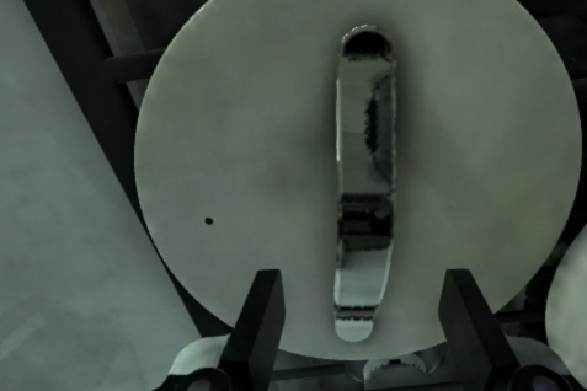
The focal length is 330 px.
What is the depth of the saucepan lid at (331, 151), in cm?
13.9
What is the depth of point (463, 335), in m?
0.092
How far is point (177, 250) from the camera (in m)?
0.165
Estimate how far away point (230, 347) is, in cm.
7.9
